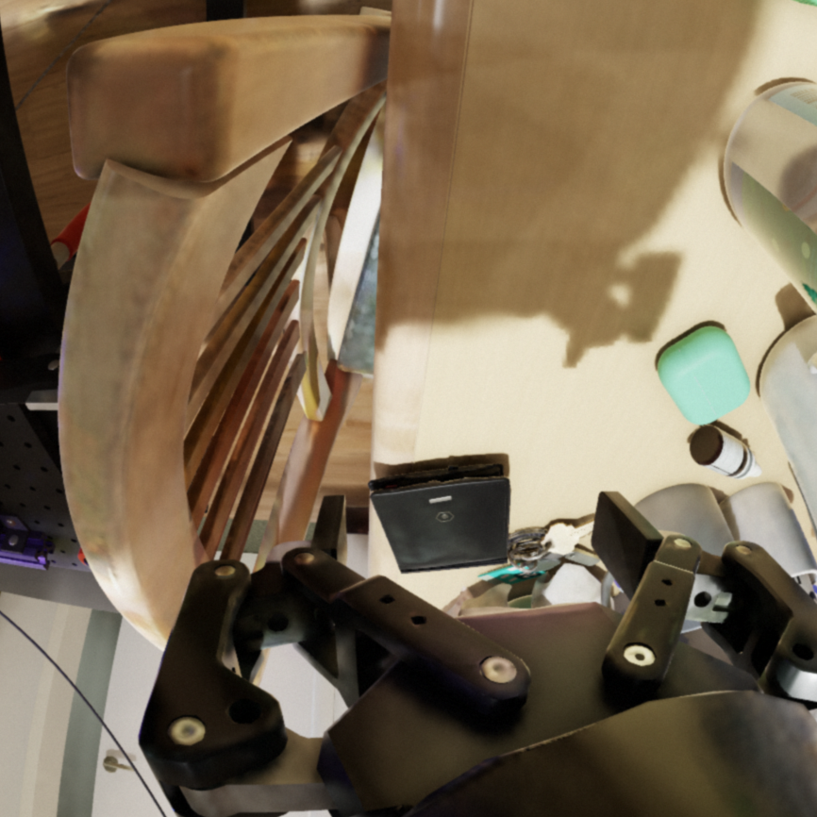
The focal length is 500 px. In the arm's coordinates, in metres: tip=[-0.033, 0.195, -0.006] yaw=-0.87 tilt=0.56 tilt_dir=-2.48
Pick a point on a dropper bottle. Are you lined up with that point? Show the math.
Dropper bottle: pixel (729, 460)
Going straight down, the gripper lands at: (450, 344)
Error right in the image ≈ 0.181 m
Error up in the image ≈ -0.054 m
Image right, in the arm's axes = (cos(yaw), sin(yaw)) = (cos(-0.87), sin(-0.87)) = (0.645, -0.764)
Image up, in the arm's axes = (-sin(yaw), cos(yaw)) = (0.764, 0.645)
Move = error right · image right + error up · image up = 0.181 · (0.645, -0.764) + (-0.054) · (0.764, 0.645) = (0.075, -0.173) m
New position = tip + move = (-0.033, 0.195) + (0.075, -0.173) = (0.042, 0.022) m
Distance to move = √(0.075² + (-0.173)²) = 0.189 m
Lined up (within 0.02 m)? 0.189 ≥ 0.02, so no
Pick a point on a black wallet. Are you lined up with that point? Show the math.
Black wallet: pixel (423, 509)
Going straight down, the gripper lands at: (450, 344)
Error right in the image ≈ -0.007 m
Error up in the image ≈ -0.106 m
Image right, in the arm's axes = (cos(yaw), sin(yaw)) = (cos(-0.87), sin(-0.87)) = (0.645, -0.764)
Image up, in the arm's axes = (-sin(yaw), cos(yaw)) = (0.764, 0.645)
Move = error right · image right + error up · image up = -0.007 · (0.645, -0.764) + (-0.106) · (0.764, 0.645) = (-0.085, -0.063) m
New position = tip + move = (-0.033, 0.195) + (-0.085, -0.063) = (-0.118, 0.132) m
Distance to move = √((-0.085)² + (-0.063)²) = 0.106 m
Lined up (within 0.02 m)? 0.106 ≥ 0.02, so no
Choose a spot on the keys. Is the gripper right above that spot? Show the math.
Keys: pixel (560, 544)
Going straight down, the gripper lands at: (450, 344)
Error right in the image ≈ 0.101 m
Error up in the image ≈ -0.170 m
Image right, in the arm's axes = (cos(yaw), sin(yaw)) = (cos(-0.87), sin(-0.87)) = (0.645, -0.764)
Image up, in the arm's axes = (-sin(yaw), cos(yaw)) = (0.764, 0.645)
Move = error right · image right + error up · image up = 0.101 · (0.645, -0.764) + (-0.170) · (0.764, 0.645) = (-0.065, -0.187) m
New position = tip + move = (-0.033, 0.195) + (-0.065, -0.187) = (-0.098, 0.008) m
Distance to move = √((-0.065)² + (-0.187)²) = 0.198 m
Lined up (within 0.02 m)? 0.198 ≥ 0.02, so no
